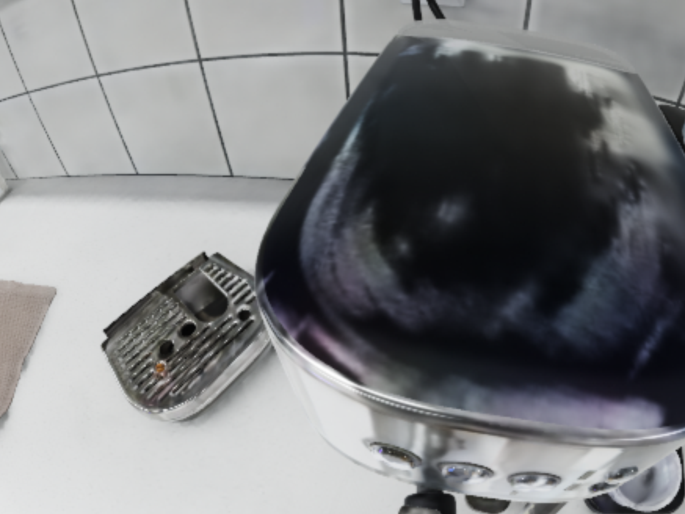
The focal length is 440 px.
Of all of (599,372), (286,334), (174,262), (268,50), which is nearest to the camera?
(599,372)

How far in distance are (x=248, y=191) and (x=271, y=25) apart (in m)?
0.255

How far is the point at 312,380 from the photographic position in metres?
0.106

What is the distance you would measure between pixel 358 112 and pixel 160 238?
1.655ft

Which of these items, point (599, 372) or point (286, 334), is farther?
point (286, 334)

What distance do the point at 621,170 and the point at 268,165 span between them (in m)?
0.563

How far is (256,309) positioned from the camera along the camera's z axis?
0.440 m

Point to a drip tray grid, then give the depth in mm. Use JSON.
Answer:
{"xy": [174, 336], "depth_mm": 431}

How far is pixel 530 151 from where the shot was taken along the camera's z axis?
0.148m

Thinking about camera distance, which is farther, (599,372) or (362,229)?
(362,229)

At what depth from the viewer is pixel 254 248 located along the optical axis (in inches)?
22.34

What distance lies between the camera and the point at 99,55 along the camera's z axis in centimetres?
55.8

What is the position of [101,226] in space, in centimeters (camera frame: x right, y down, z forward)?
(-39.7, -5.7, 64.9)

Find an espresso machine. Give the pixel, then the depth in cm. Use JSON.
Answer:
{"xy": [496, 356], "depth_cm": 9.5}

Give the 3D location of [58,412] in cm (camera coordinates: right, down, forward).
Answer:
(-34.3, 17.2, 42.5)

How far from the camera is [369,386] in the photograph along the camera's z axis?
0.097m

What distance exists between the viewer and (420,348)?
0.099 meters

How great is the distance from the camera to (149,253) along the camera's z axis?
58.7cm

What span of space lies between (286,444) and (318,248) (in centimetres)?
31.8
